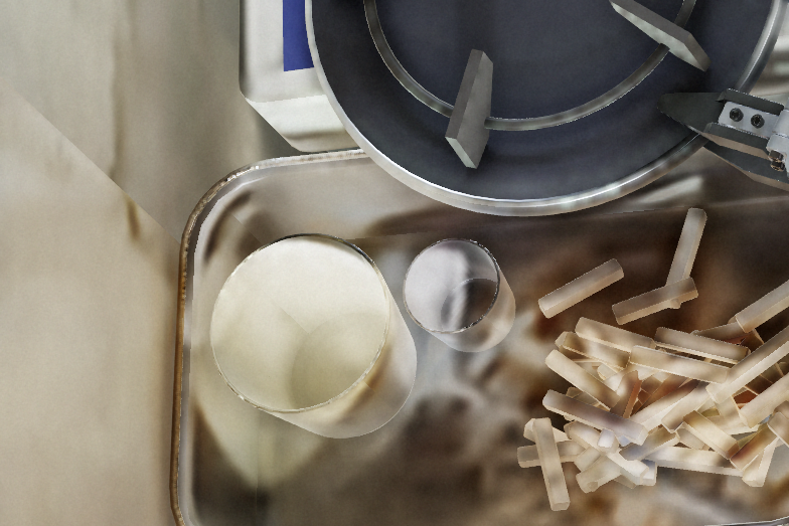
Relative to the camera, the fries at (641, 413) sits at a depth of five feet.
